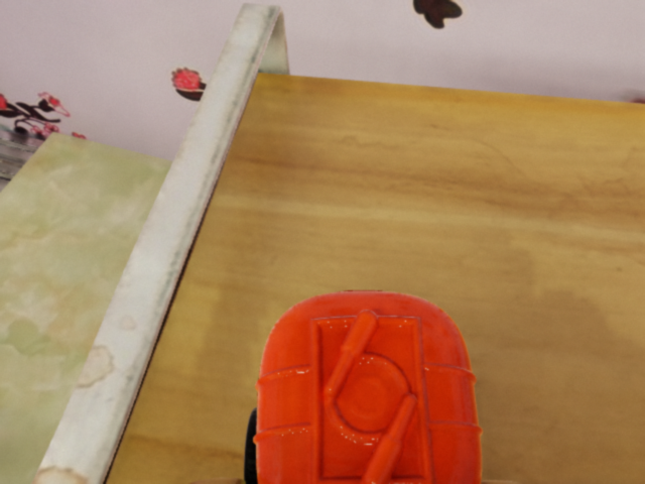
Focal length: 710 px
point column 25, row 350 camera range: 55.3 cm
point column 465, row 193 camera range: 19.1 cm
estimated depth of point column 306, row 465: 7.4 cm
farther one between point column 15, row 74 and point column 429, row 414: Point column 15, row 74
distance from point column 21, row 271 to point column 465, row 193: 50.8 cm
